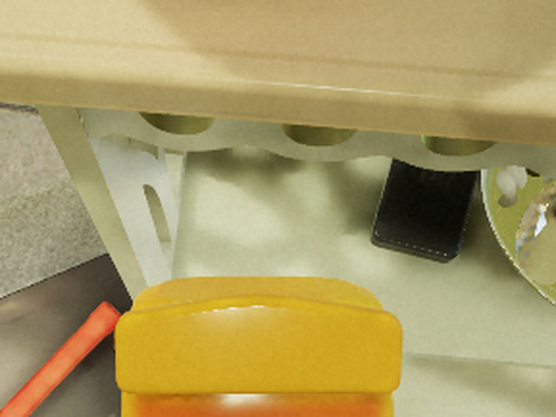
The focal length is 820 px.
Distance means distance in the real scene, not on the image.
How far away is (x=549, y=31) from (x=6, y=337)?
819 mm

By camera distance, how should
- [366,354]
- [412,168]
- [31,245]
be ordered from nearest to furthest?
[366,354] → [412,168] → [31,245]

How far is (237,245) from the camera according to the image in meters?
0.51

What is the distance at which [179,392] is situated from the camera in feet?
0.26

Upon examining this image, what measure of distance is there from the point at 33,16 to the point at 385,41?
0.07 metres

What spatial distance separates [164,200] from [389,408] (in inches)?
14.28

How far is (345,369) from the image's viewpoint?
7.9 centimetres

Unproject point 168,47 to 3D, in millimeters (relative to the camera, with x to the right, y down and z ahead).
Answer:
(-22, -33, 165)

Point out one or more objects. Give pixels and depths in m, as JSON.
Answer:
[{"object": "metal spoon", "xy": [547, 237], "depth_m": 0.515}, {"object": "orange badminton racket", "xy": [47, 383], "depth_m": 0.843}, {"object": "small greyish ovals", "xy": [501, 179], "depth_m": 0.523}]

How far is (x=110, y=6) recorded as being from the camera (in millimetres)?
168

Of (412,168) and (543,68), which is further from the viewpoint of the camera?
(412,168)

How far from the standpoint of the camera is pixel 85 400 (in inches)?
34.06

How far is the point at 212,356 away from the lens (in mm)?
78

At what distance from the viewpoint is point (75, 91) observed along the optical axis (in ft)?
0.56

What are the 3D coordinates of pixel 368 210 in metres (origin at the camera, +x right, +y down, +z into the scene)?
(0.057, 0.001, 0.522)

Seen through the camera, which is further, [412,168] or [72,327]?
[72,327]

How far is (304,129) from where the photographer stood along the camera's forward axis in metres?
0.24

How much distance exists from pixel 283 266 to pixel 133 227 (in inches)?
7.07
